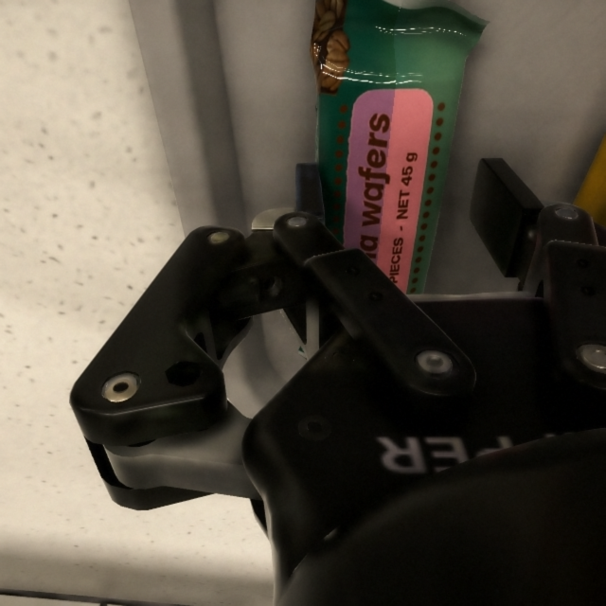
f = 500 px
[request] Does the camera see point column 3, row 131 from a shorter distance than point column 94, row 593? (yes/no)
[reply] Yes
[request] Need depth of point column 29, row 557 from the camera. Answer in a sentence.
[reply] Along the camera's viewing axis, point column 29, row 557 is 32.5cm out.
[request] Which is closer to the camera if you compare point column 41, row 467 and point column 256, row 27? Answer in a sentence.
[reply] Between point column 256, row 27 and point column 41, row 467, the nearer to the camera turns out to be point column 256, row 27.
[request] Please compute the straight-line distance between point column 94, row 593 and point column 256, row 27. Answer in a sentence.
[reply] Point column 94, row 593 and point column 256, row 27 are 38.1cm apart.
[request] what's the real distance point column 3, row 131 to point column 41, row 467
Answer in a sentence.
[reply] A straight line from point column 3, row 131 to point column 41, row 467 would be 18.4cm long.
